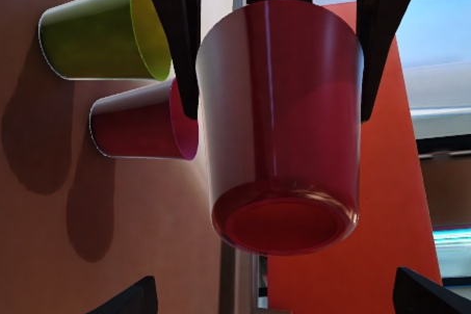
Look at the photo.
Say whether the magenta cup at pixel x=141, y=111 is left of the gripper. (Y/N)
Y
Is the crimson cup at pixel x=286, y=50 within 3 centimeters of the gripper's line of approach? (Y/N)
N
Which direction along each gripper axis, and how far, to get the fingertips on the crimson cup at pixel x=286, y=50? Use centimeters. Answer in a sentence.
It's 0.4 centimeters right, 7.2 centimeters up and 4.6 centimeters forward in the gripper's frame.
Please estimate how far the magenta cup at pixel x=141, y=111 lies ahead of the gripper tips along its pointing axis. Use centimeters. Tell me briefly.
Estimated 24.6 centimeters.
